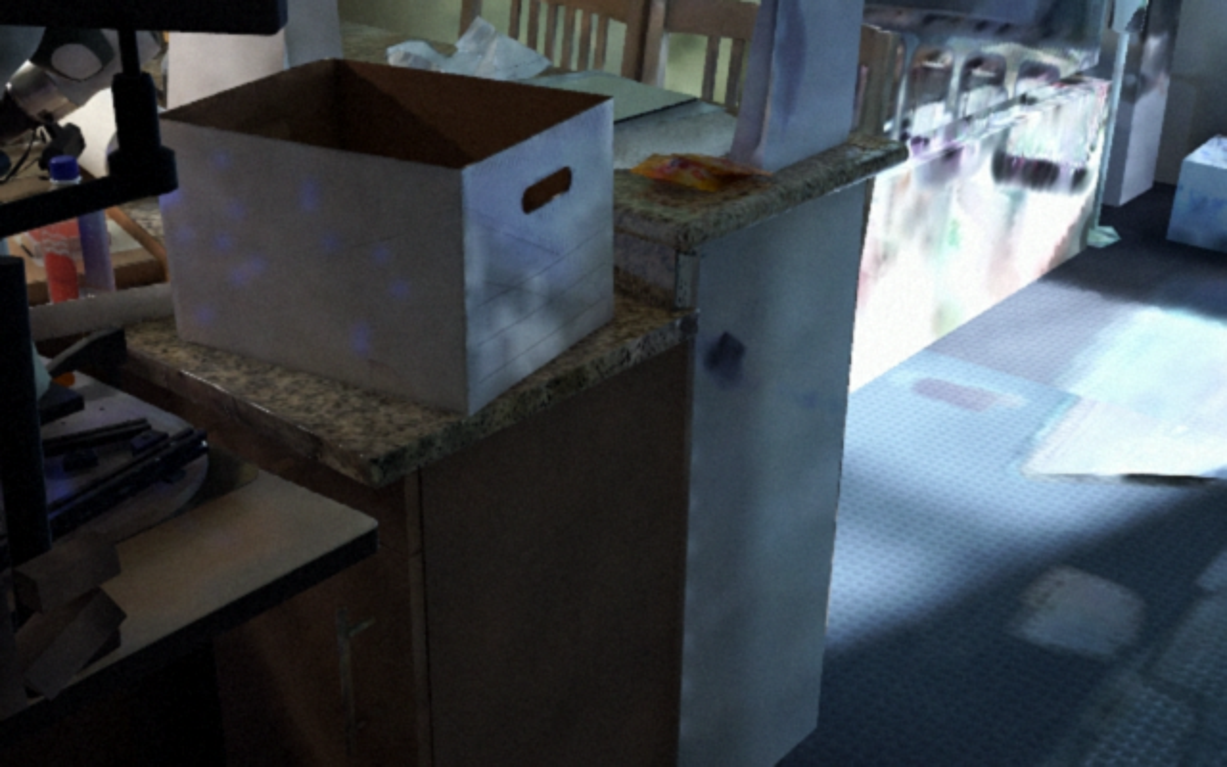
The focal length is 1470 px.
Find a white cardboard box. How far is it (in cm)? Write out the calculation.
Position in the image: (516, 252)
Endpoints: (159, 205), (613, 265)
Apparent span = sqrt((613 - 159)^2 + (265 - 205)^2) = 458 px
Actual span ≈ 49.5 cm
Depth = focal length * actual span / apparent span = 1470 * 49.5 / 458 = 158.9 cm
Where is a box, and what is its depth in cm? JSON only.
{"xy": [397, 386], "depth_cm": 150.2}
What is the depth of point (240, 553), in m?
1.124
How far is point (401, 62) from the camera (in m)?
2.211
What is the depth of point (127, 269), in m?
1.768
